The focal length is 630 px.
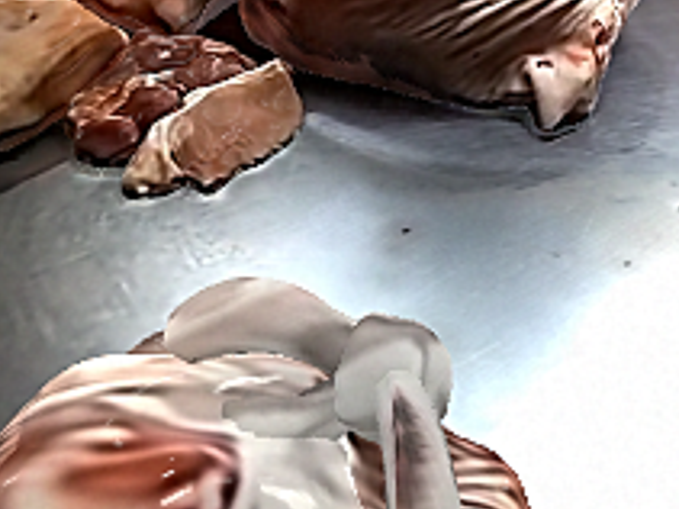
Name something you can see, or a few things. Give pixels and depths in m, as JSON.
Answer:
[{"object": "pork scraps", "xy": [101, 133], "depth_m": 0.356}]

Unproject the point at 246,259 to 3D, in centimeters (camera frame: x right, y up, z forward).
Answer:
(-4.0, 0.1, 30.1)

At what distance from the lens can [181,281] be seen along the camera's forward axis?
0.292 m

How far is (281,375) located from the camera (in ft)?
0.468

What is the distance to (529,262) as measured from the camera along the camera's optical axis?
0.288 meters

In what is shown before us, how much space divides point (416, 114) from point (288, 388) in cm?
29.0

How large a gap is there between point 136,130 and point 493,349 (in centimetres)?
23.2

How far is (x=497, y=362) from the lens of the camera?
247 mm

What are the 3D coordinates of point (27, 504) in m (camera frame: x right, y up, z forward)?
(-0.049, -0.039, 0.115)

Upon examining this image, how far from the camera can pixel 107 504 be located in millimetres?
110

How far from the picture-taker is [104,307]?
0.283m

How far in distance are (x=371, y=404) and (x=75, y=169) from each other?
299mm

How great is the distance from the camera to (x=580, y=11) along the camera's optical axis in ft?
1.149

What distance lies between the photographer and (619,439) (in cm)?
21.9
